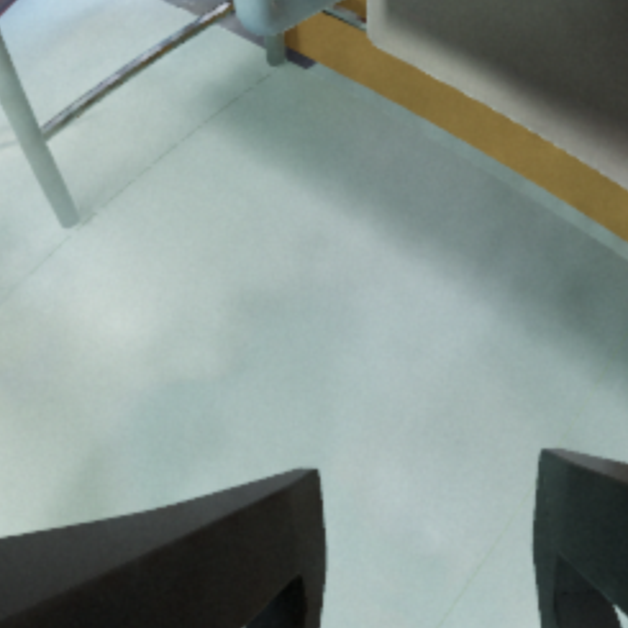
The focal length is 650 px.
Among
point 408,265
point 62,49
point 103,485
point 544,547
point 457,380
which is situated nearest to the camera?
point 544,547

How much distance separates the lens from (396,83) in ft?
3.66

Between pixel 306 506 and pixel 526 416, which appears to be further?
pixel 526 416

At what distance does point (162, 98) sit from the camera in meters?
1.19

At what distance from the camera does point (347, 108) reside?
45.24 inches

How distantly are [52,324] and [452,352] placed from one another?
600 millimetres

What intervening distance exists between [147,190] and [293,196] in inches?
9.86

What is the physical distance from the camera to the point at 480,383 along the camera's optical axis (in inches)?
34.19

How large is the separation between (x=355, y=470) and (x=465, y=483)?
144mm

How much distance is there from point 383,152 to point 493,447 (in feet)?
1.78

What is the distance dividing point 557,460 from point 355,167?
104.7 centimetres

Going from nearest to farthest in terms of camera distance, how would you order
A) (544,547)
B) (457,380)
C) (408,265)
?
(544,547), (457,380), (408,265)

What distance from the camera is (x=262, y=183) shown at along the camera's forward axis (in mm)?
1063

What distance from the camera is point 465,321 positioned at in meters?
0.92

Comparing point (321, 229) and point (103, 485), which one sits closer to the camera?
point (103, 485)

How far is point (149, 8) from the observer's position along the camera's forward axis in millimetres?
1353

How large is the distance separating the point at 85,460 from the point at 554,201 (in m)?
0.84

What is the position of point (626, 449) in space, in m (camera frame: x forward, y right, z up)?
(0.806, 0.428, -0.187)

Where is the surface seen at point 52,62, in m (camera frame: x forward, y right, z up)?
(1.275, -0.582, 0.542)

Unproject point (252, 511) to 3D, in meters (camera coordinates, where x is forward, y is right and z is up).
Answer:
(0.050, -0.005, -0.016)

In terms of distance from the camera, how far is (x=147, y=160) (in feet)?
3.62

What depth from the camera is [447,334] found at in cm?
90.9

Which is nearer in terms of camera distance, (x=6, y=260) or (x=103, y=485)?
(x=103, y=485)
